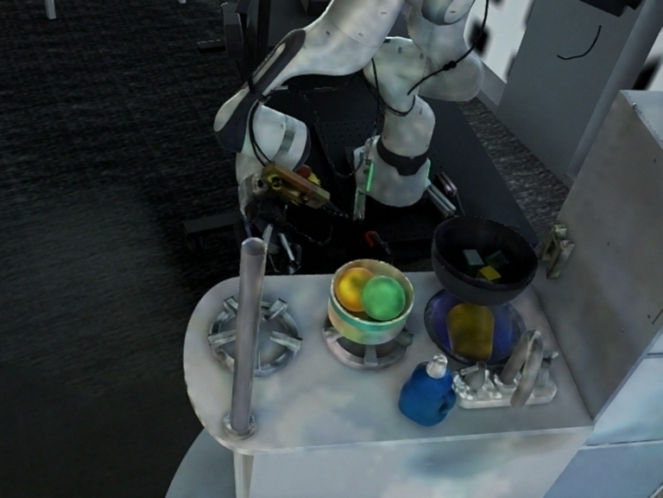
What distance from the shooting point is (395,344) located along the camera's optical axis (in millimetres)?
1115

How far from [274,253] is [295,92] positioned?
0.938 ft

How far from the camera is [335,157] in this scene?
1.875 metres

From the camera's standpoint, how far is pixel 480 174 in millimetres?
1926

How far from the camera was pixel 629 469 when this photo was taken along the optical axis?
4.042 feet

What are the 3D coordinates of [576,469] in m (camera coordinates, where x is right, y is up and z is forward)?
(0.401, -0.362, 1.201)

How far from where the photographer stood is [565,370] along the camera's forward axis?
112.4 cm

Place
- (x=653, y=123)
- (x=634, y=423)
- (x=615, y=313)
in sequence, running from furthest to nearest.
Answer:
(x=634, y=423) > (x=615, y=313) > (x=653, y=123)

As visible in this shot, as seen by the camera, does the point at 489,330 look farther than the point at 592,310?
Yes

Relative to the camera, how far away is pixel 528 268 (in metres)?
1.184

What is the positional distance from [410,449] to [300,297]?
0.943 ft

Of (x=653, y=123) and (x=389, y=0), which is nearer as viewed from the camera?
(x=653, y=123)

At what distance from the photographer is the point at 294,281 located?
1.175 metres

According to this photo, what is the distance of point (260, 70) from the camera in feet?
4.186

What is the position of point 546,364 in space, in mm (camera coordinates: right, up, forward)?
(307, -164, 1046)

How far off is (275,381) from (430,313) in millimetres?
281

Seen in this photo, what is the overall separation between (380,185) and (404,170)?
0.076 meters
